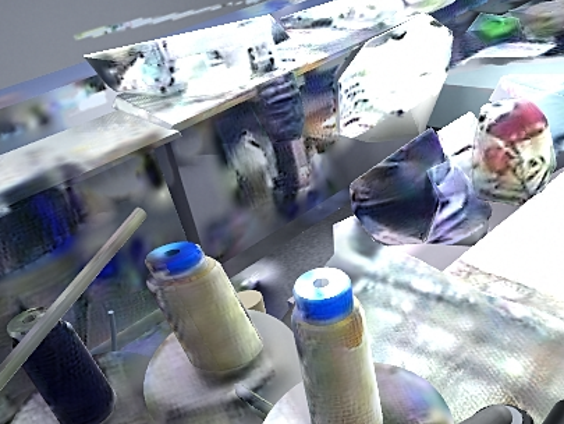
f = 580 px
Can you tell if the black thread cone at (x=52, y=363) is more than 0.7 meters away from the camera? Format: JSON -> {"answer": false}
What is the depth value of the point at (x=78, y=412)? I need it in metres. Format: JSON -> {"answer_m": 0.478}
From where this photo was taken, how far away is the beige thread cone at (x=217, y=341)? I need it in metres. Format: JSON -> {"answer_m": 0.444}
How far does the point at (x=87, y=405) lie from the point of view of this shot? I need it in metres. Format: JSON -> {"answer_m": 0.480}
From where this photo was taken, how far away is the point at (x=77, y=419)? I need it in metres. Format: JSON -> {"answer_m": 0.480}
